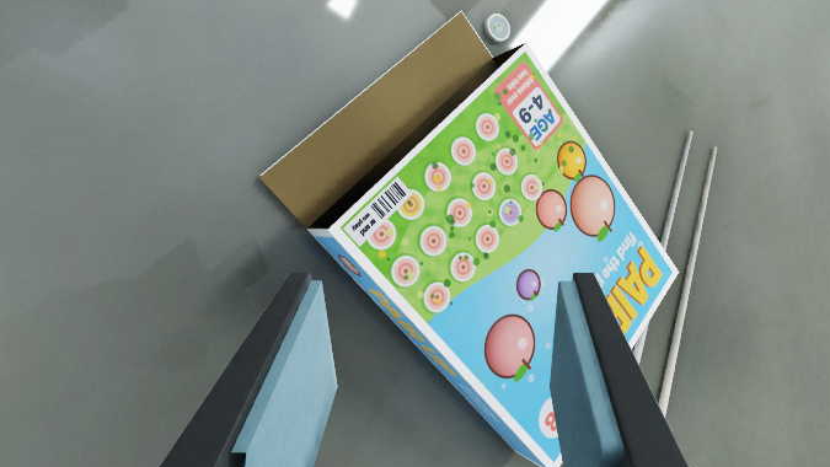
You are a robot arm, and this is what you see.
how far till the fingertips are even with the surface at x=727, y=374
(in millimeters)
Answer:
Approximately 236 millimeters
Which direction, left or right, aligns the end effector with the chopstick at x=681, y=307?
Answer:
Right
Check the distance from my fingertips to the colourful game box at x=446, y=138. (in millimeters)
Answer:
Approximately 163 millimeters
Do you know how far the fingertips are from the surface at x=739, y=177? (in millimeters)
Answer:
Approximately 420 millimeters
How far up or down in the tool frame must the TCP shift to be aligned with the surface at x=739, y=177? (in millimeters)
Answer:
113 millimeters down
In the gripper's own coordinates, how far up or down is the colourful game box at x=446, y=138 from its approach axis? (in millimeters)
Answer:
16 millimeters down
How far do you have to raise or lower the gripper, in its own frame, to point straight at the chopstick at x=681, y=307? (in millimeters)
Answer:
178 millimeters down
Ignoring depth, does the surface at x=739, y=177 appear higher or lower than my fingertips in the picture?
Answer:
Higher
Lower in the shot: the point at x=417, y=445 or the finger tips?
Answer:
The point at x=417, y=445
